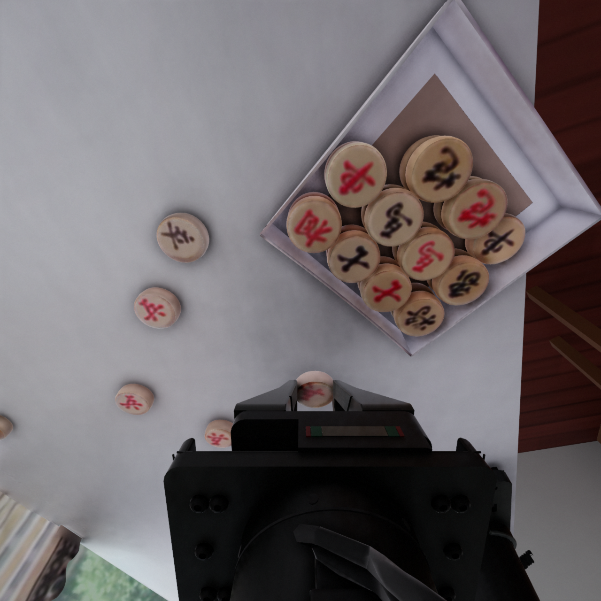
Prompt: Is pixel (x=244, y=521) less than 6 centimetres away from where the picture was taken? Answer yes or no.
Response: No.

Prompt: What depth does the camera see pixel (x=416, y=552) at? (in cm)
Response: Approximately 7.8 centimetres.

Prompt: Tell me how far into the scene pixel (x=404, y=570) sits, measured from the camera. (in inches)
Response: Approximately 2.7 inches.

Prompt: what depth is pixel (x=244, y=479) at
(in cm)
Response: Approximately 8.9 centimetres.

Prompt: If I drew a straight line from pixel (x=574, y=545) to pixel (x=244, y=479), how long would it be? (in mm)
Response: Approximately 1703 millimetres.

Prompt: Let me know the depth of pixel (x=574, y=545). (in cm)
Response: Approximately 110.6 centimetres.

